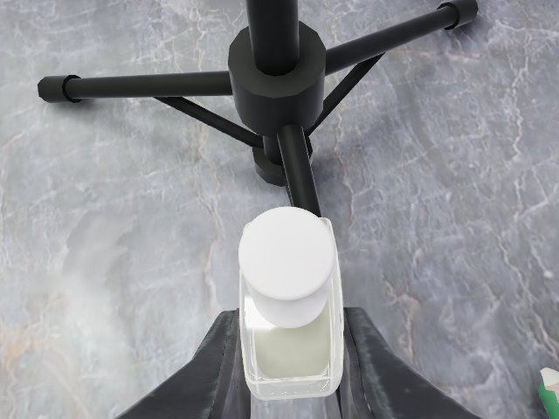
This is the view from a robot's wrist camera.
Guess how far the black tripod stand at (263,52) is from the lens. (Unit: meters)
0.161
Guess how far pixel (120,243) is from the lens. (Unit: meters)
0.231
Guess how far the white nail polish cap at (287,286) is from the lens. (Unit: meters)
0.095
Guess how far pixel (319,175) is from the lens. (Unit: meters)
0.239
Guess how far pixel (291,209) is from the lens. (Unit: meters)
0.099
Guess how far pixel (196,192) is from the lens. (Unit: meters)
0.238
